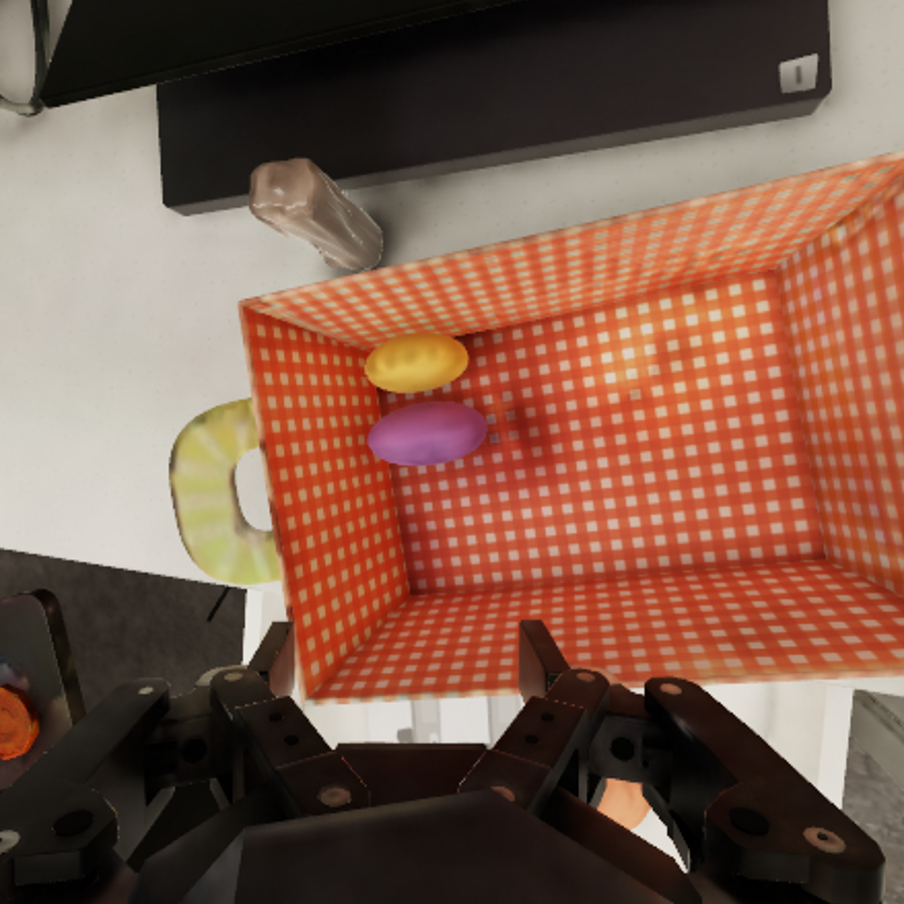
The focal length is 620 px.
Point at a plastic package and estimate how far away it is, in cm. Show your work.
Pixel: (346, 241)
Edge pixels: (301, 238), (336, 185)
Apparent size = √((336 − 301)² + (238 − 185)²) = 64 px
True size ≈ 3.0 cm
Distance = focal length × true size / apparent size = 620 × 3.0 / 64 = 29.1 cm
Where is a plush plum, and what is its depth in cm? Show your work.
Pixel: (441, 443)
Edge pixels: (369, 433), (485, 433)
Apparent size = 485 − 369 = 116 px
True size ≈ 5.8 cm
Distance = focal length × true size / apparent size = 620 × 5.8 / 116 = 31.0 cm
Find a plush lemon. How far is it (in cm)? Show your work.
Pixel: (402, 371)
Edge pixels: (366, 363), (467, 363)
Apparent size = 467 − 366 = 101 px
True size ≈ 5.1 cm
Distance = focal length × true size / apparent size = 620 × 5.1 / 101 = 31.3 cm
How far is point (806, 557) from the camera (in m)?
0.304
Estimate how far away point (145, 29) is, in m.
0.286
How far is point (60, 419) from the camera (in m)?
0.423
